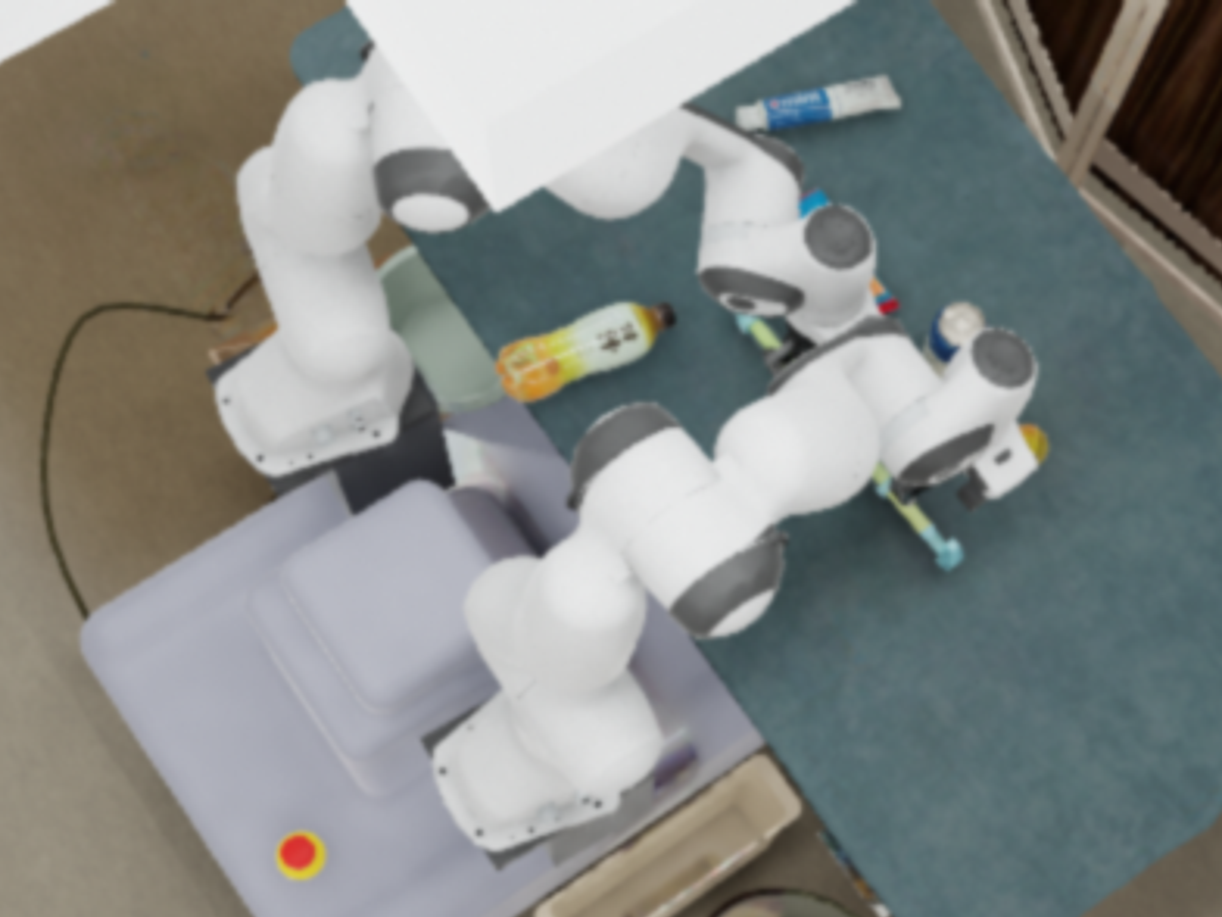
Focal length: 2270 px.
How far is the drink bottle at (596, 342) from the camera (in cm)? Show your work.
Actual size ≈ 20.0 cm
Edge pixels: (502, 380), (660, 317)
Size in pixels = √((660 − 502)² + (380 − 317)²) = 170 px
Distance = focal length × actual size / size in pixels = 2270 × 20.0 / 170 = 267.1 cm
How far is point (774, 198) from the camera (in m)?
2.31
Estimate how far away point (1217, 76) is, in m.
3.03
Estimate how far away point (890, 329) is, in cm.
227.2
